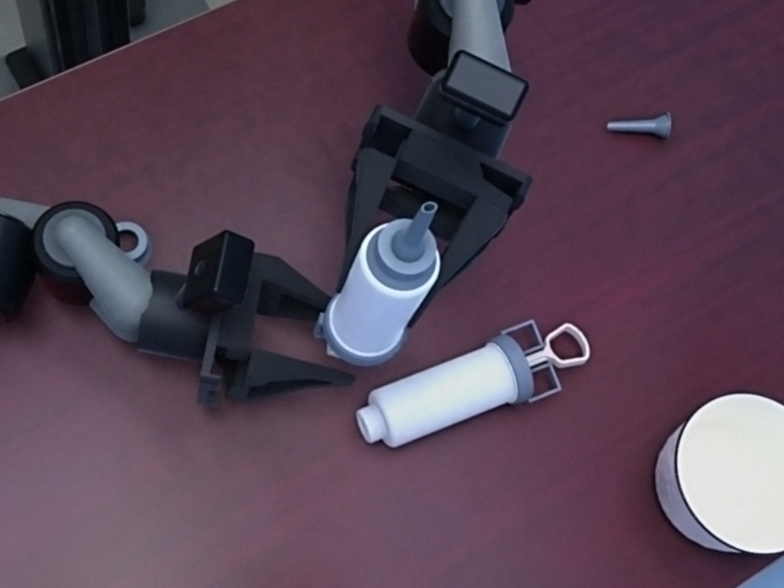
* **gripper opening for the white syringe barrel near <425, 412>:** 0.043 metres
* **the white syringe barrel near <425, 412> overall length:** 0.118 metres
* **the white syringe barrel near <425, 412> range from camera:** 0.731 metres
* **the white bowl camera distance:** 0.794 metres
